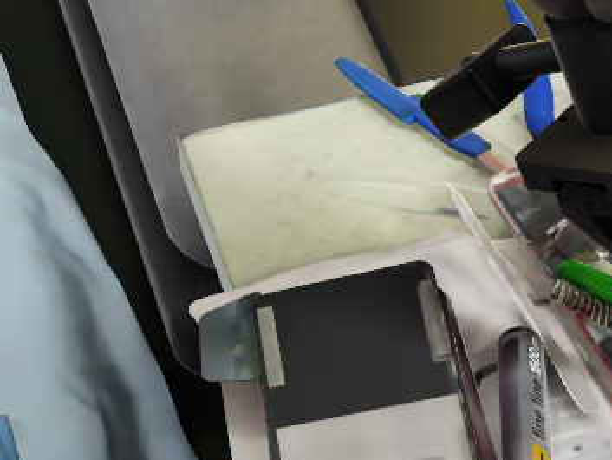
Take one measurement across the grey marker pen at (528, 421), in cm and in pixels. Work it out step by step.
Actual span ≈ 1.9 cm
Edge pixels: (501, 423), (549, 420)
Span in the image = √((549 − 501)² + (423 − 420)²) = 48 px
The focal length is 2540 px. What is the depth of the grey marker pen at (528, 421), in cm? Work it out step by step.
Distance from the camera = focal length × actual span / span in the image = 2540 × 1.9 / 48 = 100.5 cm
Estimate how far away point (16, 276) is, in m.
1.553
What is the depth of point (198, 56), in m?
1.420
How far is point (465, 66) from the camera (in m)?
1.018
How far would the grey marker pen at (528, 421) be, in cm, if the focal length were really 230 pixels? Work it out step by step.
Distance from the camera = focal length × actual span / span in the image = 230 × 1.9 / 48 = 9.1 cm
